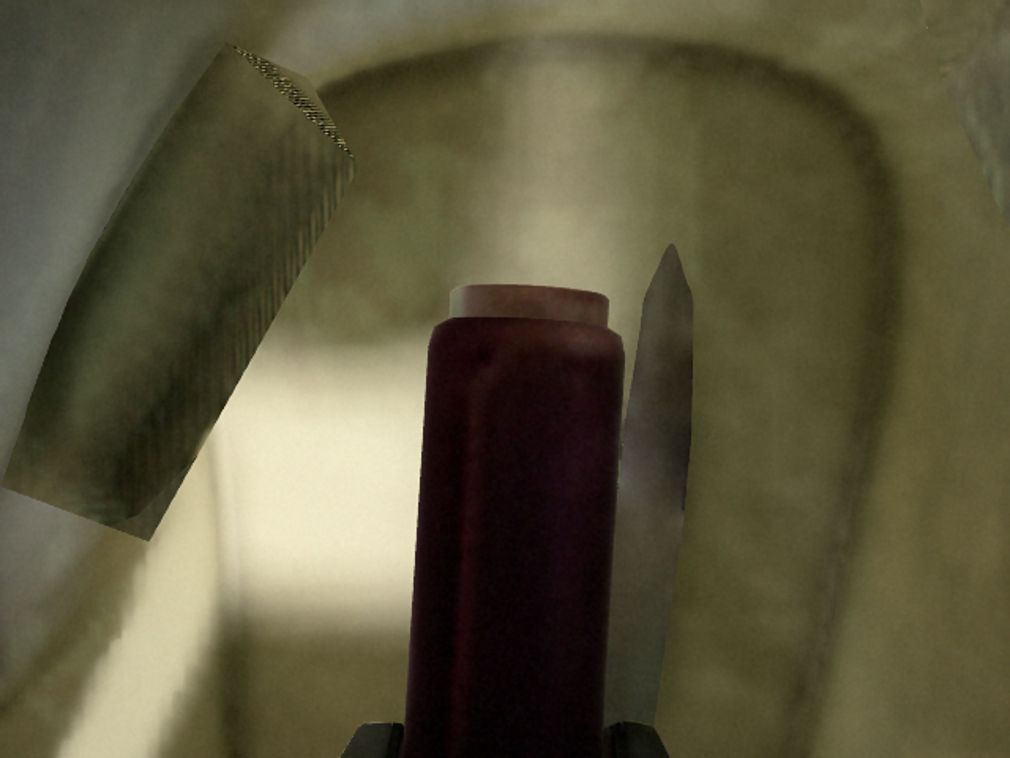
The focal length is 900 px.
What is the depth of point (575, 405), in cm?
8.3
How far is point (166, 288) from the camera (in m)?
0.070
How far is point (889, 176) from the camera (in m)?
0.138
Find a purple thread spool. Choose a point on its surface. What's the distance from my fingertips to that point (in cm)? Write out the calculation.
Where the fingertips would meet: pixel (505, 755), depth ≈ 9.8 cm
Purple thread spool: pixel (531, 352), depth ≈ 8.2 cm
Ahead = object depth − fingertip depth = 8.2 − 9.8 = -1.6 cm
Right of the fingertips ≈ 0.2 cm
Down from the fingertips ≈ -4.3 cm
Distance = √(ahead² + right² + down²) = √((-1.6)² + 0.2² + (-4.3)²) = 4.6 cm
